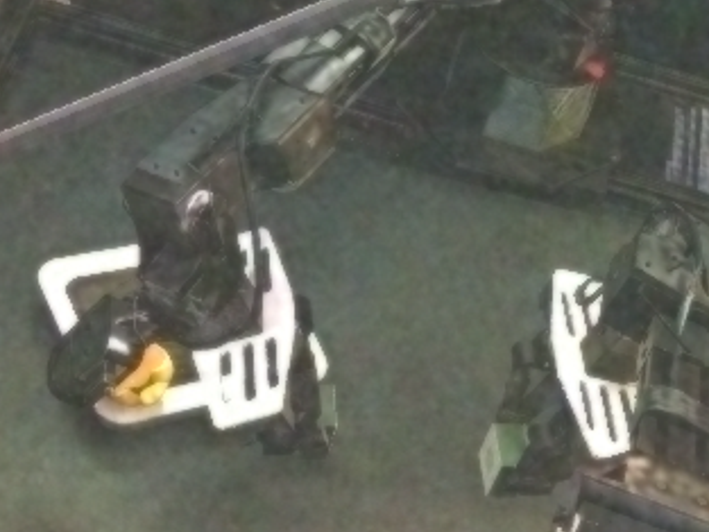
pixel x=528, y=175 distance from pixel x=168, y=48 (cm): 33
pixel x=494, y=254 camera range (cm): 135
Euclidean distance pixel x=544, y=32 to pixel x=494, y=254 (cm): 19
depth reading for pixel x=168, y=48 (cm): 141
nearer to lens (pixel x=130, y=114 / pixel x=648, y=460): pixel x=648, y=460
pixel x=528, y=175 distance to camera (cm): 138
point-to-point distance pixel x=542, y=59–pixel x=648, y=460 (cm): 68
